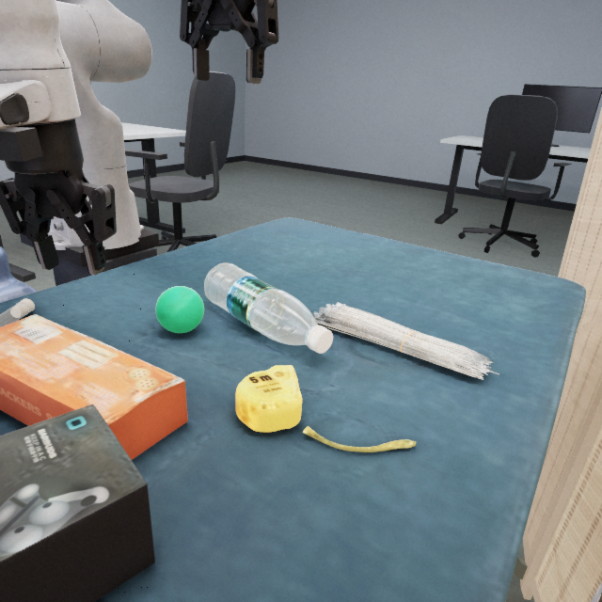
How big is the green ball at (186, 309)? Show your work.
Real size ≈ 6.1 cm
Edge pixels: (155, 309), (204, 309)
Size in pixels = 204 − 155 = 49 px
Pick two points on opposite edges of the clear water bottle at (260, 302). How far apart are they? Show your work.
Real size ≈ 6.2 cm
Edge pixels: (248, 326), (270, 285)
Size in pixels = √((270 − 248)² + (326 − 285)²) = 47 px
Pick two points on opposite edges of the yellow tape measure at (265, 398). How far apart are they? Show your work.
Real size ≈ 6.4 cm
Edge pixels: (236, 398), (301, 398)
Size in pixels = 301 − 236 = 65 px
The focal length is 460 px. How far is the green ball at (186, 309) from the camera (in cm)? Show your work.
Distance = focal length × real size / size in pixels = 460 × 6.1 / 49 = 57.3 cm
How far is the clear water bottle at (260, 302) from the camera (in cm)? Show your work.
Distance = focal length × real size / size in pixels = 460 × 6.2 / 47 = 60.7 cm
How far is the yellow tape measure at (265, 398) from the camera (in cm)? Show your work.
Distance = focal length × real size / size in pixels = 460 × 6.4 / 65 = 45.3 cm
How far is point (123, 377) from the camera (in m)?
0.427
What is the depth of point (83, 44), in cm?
71.1
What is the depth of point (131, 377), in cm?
42.8
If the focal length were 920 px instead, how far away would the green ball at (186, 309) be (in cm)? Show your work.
Distance = focal length × real size / size in pixels = 920 × 6.1 / 49 = 114.5 cm
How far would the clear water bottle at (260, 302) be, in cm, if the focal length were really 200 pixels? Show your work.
Distance = focal length × real size / size in pixels = 200 × 6.2 / 47 = 26.4 cm
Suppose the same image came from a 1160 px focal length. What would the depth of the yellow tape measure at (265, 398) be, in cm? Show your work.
Distance = focal length × real size / size in pixels = 1160 × 6.4 / 65 = 114.2 cm
